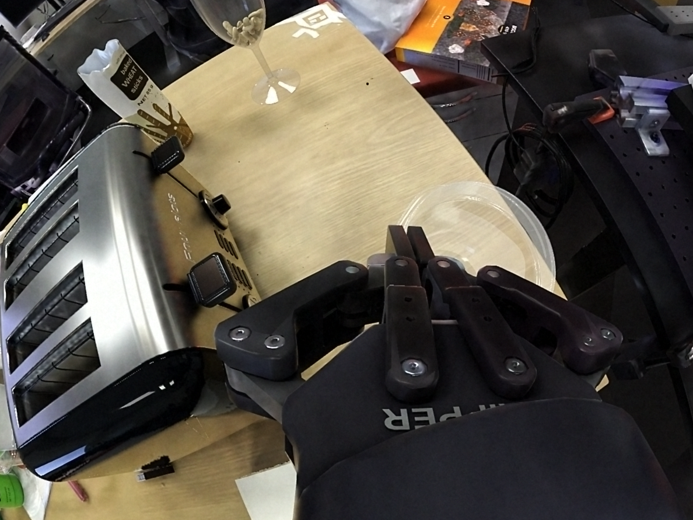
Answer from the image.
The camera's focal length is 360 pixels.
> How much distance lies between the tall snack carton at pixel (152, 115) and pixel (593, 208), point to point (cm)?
approx 129.4 centimeters
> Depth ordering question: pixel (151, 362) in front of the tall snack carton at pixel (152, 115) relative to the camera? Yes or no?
yes
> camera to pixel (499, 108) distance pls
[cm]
76.3 centimeters, roughly.
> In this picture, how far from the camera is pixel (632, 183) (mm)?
Close to 284 millimeters.
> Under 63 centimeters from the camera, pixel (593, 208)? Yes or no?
no
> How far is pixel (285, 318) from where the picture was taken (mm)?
96 millimeters, roughly.
